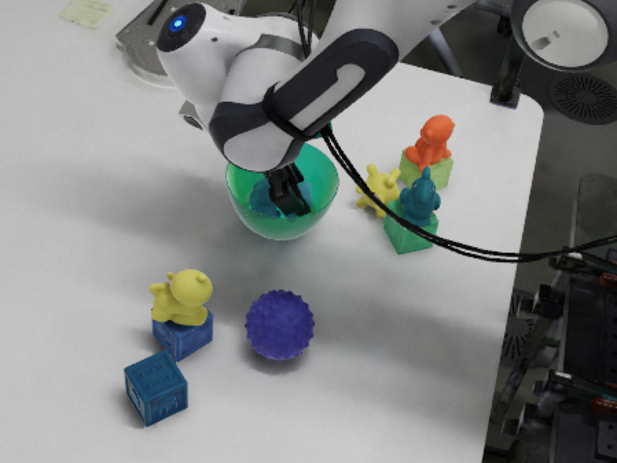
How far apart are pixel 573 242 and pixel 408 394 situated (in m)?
0.294

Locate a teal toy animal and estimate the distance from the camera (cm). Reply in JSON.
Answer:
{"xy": [422, 197], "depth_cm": 123.4}

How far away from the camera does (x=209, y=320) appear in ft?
3.796

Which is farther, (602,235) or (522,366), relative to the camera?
(522,366)

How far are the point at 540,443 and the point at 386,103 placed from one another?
2.089 feet

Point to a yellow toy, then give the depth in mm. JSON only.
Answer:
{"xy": [184, 293], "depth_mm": 1086}

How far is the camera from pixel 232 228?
1321 mm

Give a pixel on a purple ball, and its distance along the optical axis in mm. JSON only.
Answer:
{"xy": [282, 338], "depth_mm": 1128}

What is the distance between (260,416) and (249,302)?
0.169m

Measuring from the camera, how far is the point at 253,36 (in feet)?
3.404

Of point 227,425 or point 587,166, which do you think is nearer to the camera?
point 227,425

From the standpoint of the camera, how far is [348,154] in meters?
1.441

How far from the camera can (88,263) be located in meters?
1.259

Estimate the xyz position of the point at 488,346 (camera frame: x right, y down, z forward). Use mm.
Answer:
(232, 149, 1226)

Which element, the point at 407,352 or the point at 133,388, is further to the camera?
the point at 407,352

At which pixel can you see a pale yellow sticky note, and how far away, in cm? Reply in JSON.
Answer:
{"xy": [80, 14], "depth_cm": 160.0}

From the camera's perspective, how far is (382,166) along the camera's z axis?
4.693 feet

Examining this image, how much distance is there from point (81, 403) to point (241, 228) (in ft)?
1.093

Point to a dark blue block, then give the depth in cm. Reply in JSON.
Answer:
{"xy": [157, 393], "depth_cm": 107.5}

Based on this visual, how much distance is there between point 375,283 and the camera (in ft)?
4.197

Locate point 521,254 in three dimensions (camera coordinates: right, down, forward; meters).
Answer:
(0.230, 0.025, 1.028)

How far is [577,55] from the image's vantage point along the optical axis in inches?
29.56
